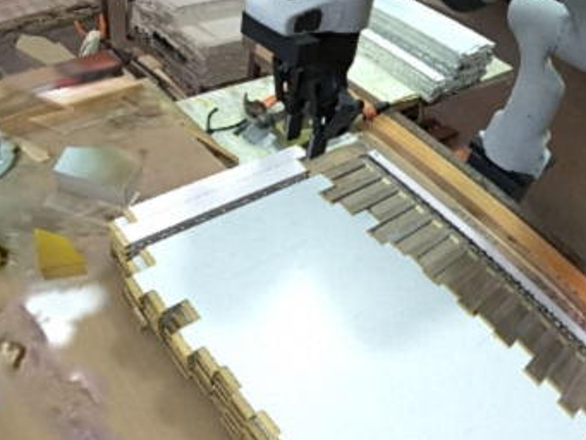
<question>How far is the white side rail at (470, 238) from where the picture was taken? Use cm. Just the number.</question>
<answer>87.6</answer>
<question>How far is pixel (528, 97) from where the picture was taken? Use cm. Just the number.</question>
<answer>94.3</answer>
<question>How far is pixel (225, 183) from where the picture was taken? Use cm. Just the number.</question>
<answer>53.3</answer>
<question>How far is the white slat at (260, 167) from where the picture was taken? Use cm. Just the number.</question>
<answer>56.1</answer>
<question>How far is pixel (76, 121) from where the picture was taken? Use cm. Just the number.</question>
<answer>68.0</answer>
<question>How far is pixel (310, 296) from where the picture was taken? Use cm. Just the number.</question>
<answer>44.3</answer>
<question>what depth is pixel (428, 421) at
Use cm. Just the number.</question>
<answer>36.9</answer>
